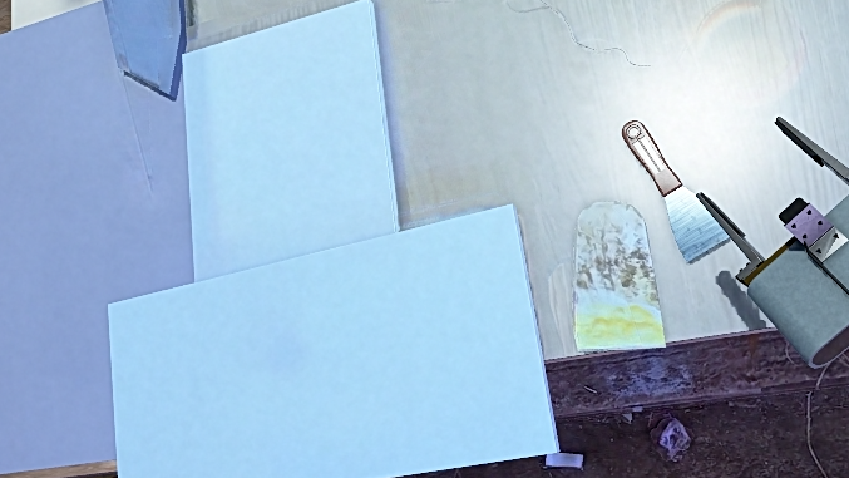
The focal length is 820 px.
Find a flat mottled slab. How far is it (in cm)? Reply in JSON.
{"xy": [601, 309], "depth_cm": 93.6}
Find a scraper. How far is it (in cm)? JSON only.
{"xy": [702, 233], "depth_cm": 90.9}
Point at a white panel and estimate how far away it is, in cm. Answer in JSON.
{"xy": [220, 423], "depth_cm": 104.1}
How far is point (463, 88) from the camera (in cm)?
104.6
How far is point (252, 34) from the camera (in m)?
1.15
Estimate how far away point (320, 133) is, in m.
1.08
